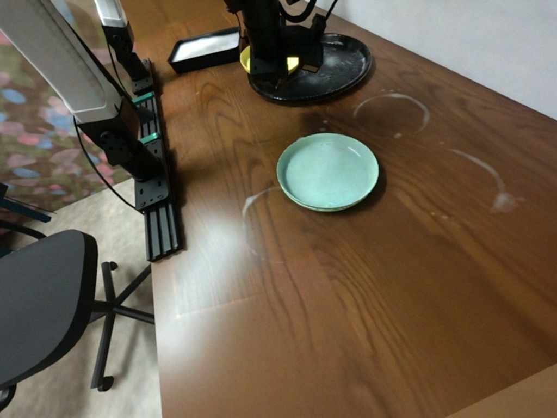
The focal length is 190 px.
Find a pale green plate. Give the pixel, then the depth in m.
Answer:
(332, 170), 0.384 m

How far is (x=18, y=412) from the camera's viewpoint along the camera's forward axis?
0.921 meters

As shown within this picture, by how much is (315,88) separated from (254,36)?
28.9cm

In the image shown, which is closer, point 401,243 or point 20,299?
point 401,243

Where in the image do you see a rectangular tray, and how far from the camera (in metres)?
(222,40), 0.752 metres

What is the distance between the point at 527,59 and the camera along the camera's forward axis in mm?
369

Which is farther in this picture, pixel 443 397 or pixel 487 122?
pixel 487 122

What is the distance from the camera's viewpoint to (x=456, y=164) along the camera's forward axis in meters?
0.358

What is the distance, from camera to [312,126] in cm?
47.0

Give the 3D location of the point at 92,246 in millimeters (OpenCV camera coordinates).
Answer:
(-731, 147, 767)

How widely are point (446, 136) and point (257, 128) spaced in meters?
0.412

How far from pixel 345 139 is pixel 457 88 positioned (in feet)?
1.028

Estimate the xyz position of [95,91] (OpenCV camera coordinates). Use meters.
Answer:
(-0.258, -0.166, 0.275)

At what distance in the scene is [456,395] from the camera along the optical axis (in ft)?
0.713

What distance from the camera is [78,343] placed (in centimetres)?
103.2

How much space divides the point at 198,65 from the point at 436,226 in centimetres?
85.8

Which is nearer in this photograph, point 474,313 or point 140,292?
point 474,313

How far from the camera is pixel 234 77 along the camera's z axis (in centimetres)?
64.8

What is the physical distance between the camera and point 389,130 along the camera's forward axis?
1.391 ft
